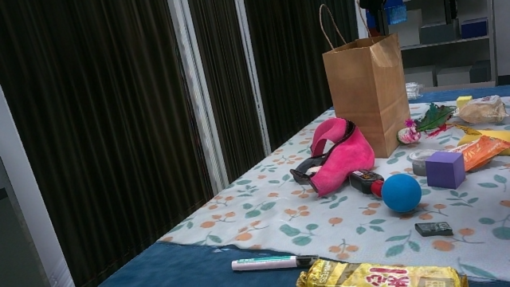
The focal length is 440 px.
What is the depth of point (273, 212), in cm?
83.0
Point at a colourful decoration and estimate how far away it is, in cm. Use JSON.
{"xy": [430, 125], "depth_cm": 96.6}
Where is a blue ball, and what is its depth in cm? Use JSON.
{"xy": [403, 192], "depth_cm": 70.9}
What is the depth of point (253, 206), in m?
0.887
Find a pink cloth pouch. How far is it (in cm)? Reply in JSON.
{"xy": [351, 148], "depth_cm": 92.4}
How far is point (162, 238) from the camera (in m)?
0.832
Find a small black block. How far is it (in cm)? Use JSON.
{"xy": [423, 229], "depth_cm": 65.6}
